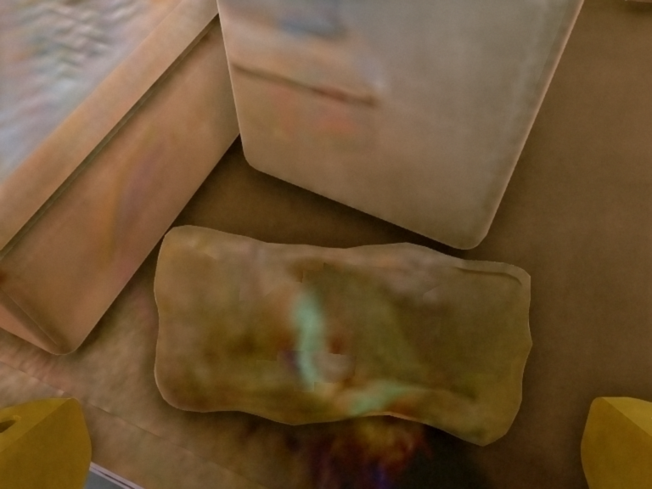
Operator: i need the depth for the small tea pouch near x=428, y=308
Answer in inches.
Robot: 4
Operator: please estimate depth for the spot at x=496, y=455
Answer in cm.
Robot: 10
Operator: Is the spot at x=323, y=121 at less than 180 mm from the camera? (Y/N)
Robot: Y
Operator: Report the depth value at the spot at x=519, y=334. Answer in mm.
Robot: 99
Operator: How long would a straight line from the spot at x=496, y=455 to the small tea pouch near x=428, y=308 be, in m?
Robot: 0.03
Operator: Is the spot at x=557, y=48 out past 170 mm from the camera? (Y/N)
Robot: N
